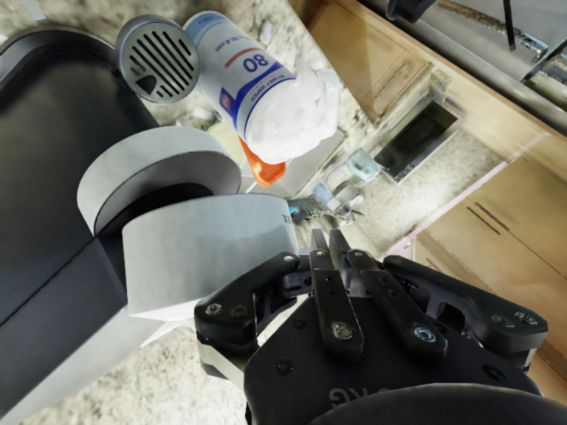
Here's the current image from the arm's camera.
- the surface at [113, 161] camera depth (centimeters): 15.9
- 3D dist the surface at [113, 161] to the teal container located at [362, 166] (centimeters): 121.0
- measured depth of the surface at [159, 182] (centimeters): 17.6
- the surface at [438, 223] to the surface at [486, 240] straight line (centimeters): 24.3
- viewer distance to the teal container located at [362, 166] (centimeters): 121.9
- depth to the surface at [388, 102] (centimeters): 121.0
